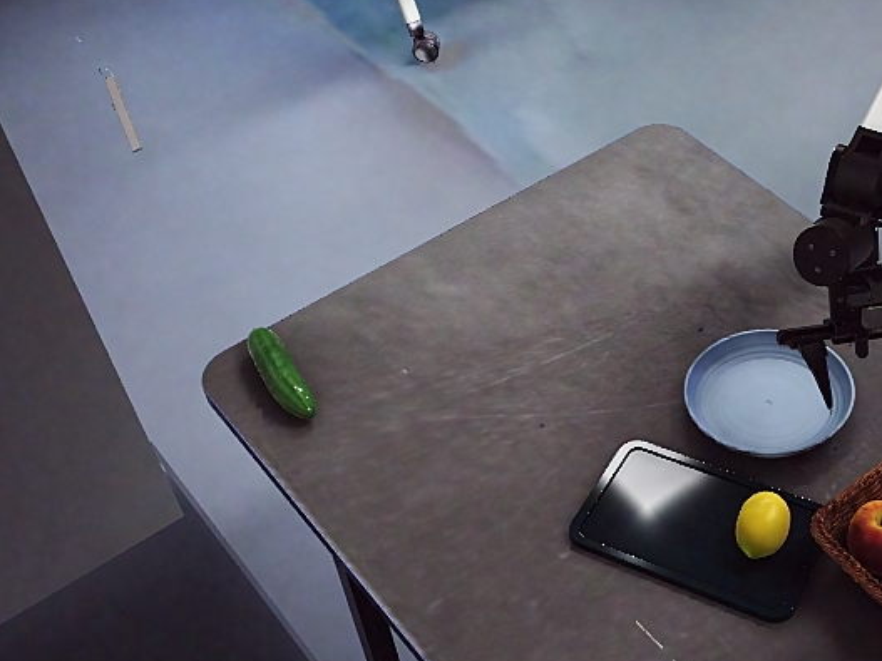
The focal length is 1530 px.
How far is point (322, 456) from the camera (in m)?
1.80
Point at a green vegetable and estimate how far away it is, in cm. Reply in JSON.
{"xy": [260, 342], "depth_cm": 188.1}
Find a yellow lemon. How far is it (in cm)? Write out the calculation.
Position in the image: (770, 514)
Endpoints: (763, 491), (763, 557)
Span in the image = 557 - 491 = 66 px
Physical span ≈ 7.0 cm
Depth = focal length × physical span / span in the image = 1530 × 7.0 / 66 = 162.3 cm
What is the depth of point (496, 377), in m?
1.87
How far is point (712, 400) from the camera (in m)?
1.81
